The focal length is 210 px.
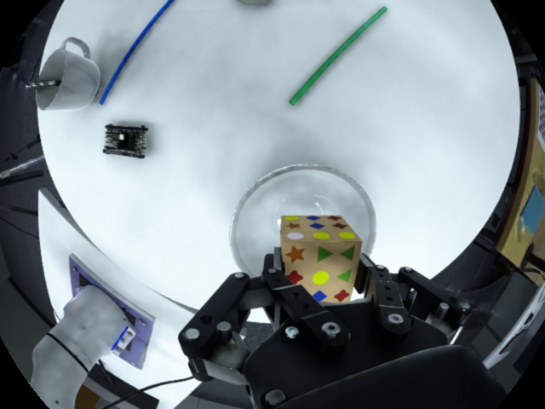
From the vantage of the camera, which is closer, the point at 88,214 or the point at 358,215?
the point at 358,215

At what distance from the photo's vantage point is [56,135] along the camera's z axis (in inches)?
9.37

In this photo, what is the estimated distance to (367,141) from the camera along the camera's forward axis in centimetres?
25.1

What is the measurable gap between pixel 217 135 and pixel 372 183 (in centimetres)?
21.8

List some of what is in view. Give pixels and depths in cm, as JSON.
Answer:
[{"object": "white cup", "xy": [73, 79], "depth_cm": 15.0}, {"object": "green stick", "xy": [307, 84], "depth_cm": 22.6}, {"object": "blue stick", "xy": [135, 45], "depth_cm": 20.3}]

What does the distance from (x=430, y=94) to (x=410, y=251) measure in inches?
10.32

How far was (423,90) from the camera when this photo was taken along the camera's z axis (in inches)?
8.89

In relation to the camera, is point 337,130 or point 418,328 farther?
point 337,130

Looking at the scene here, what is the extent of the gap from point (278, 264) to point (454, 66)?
428 millimetres

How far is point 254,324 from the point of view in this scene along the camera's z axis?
126.7 cm

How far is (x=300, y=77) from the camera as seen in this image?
0.230 metres

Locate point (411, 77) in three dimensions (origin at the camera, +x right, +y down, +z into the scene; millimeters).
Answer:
(208, -190, 221)

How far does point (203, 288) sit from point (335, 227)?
26.1cm

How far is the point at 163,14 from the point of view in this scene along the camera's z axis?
0.194 meters

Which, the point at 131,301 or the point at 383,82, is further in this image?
the point at 131,301

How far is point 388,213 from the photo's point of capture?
10.95 inches

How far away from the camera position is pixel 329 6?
0.641ft

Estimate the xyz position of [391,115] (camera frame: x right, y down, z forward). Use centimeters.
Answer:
(16.6, -12.4, 24.0)
